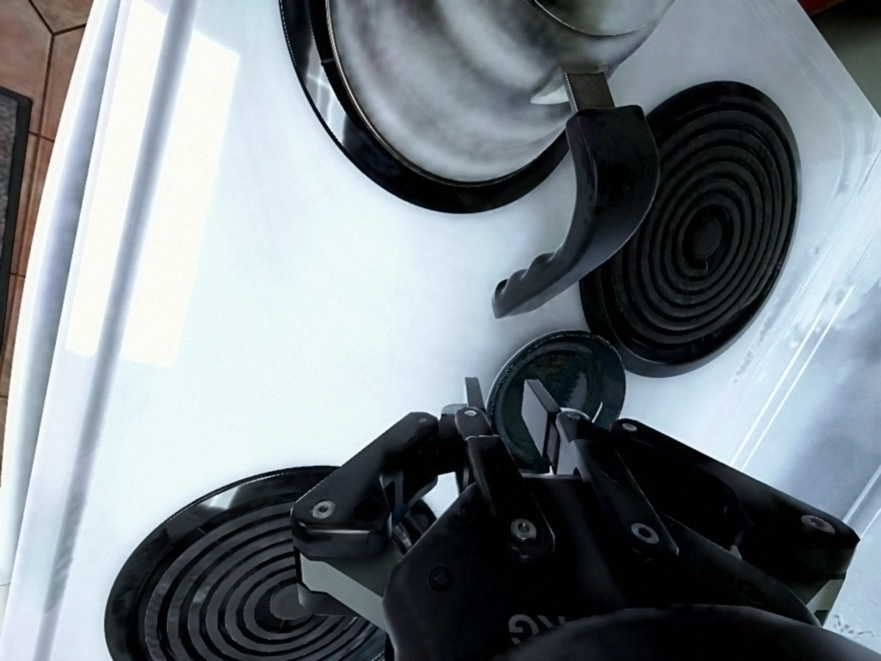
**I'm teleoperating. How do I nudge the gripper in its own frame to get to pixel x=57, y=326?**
Left by 0.303 m, up by 0.024 m, forward by 0.056 m.

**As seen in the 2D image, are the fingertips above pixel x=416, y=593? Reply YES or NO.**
YES.

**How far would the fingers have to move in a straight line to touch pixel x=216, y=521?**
~0.220 m.

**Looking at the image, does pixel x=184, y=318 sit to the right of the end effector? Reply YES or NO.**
NO.

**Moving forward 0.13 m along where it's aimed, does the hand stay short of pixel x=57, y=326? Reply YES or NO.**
NO.

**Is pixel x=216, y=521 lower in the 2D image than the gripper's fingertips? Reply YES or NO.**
YES.

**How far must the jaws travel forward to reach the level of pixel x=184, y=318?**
~0.020 m.

